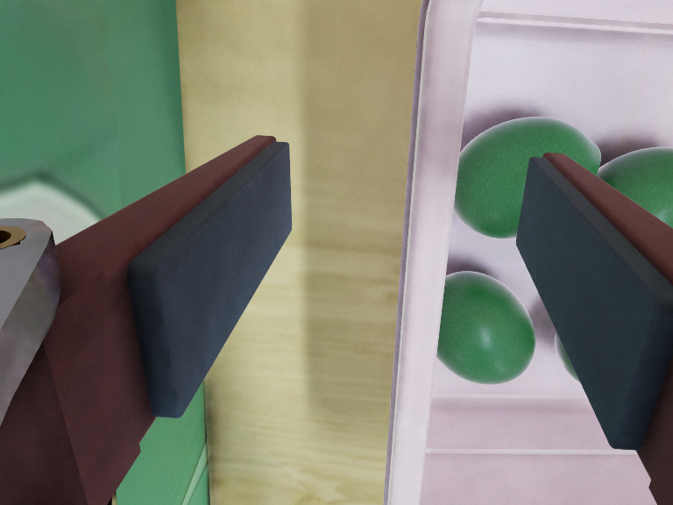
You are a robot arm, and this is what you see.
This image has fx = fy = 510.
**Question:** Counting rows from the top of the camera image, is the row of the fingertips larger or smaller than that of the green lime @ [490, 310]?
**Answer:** The row number is smaller for the fingertips.

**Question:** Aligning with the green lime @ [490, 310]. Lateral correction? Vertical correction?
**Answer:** Shift 1.7 inches right and 3.9 inches down.

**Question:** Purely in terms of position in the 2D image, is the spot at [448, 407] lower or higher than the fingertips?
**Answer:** In the 2D image, the spot at [448, 407] appears lower than the fingertips.

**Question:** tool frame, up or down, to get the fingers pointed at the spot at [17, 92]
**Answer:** For pointing at the spot at [17, 92], the required vertical shift in the gripper's own frame is up.

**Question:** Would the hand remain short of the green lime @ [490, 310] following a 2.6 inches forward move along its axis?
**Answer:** yep

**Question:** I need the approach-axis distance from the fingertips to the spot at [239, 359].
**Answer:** Looks like 6.2 inches.

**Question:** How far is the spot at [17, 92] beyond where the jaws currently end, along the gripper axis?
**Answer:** About 1.7 inches.

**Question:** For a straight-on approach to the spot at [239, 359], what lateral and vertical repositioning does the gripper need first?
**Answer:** The offset is 4.2 inches left and 6.4 inches down.

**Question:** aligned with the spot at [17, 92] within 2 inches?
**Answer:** nope

